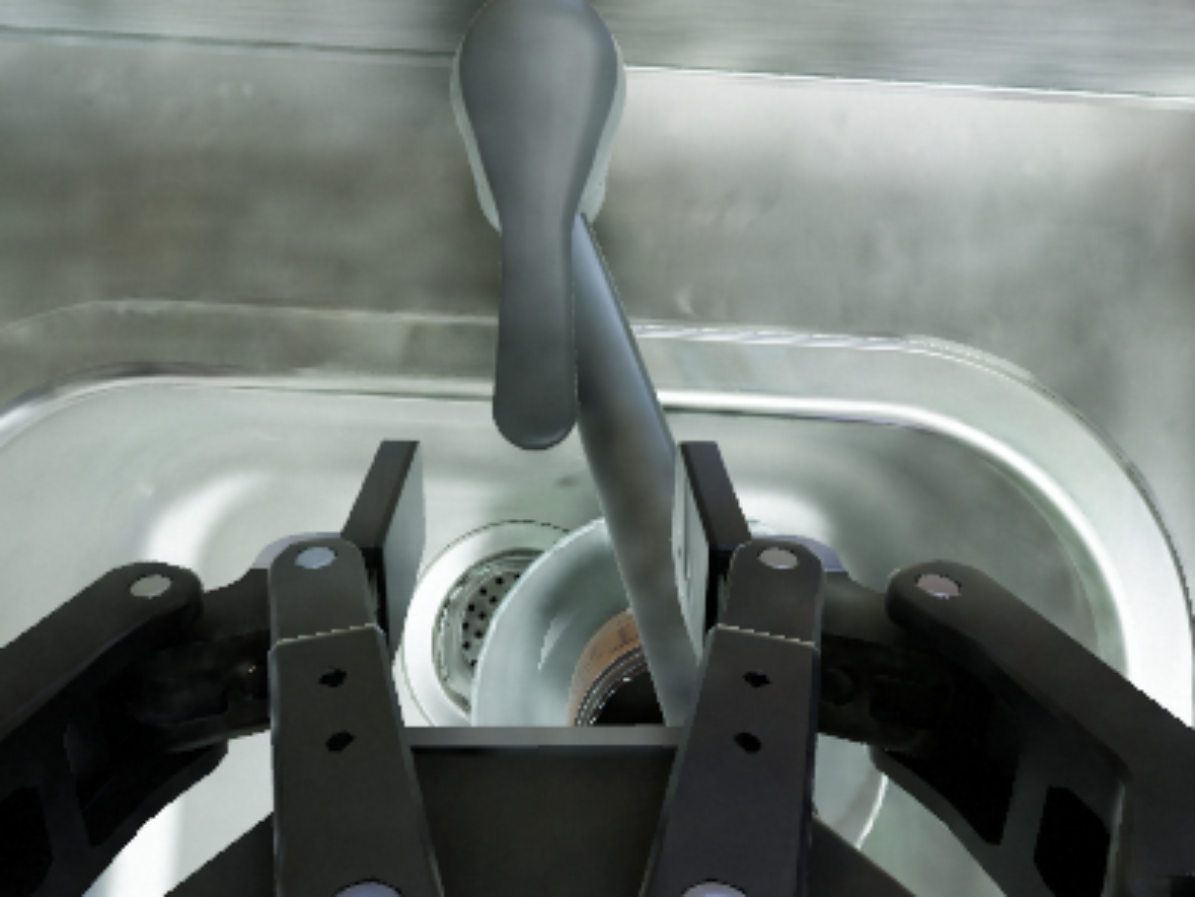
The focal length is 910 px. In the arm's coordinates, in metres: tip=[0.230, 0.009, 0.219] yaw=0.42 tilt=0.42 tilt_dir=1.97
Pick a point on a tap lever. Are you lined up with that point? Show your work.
Tap lever: pixel (561, 98)
Where the gripper would land: (548, 460)
Error right in the picture ≈ 0.003 m
Error up in the picture ≈ 0.087 m
Picture right, in the arm's axes = (cos(yaw), sin(yaw)) = (cos(0.42), sin(0.42)) = (0.913, 0.408)
Picture up, in the arm's axes = (-sin(yaw), cos(yaw)) = (-0.408, 0.913)
Move = error right · picture right + error up · picture up = 0.003 · (0.913, 0.408) + 0.087 · (-0.408, 0.913) = (-0.033, 0.081) m
Target = tip + move = (0.230, 0.009) + (-0.033, 0.081) = (0.197, 0.090) m
Length of the move = √((-0.033)² + 0.081²) = 0.087 m
Lined up (within 0.02 m)? 0.087 ≥ 0.02, so no
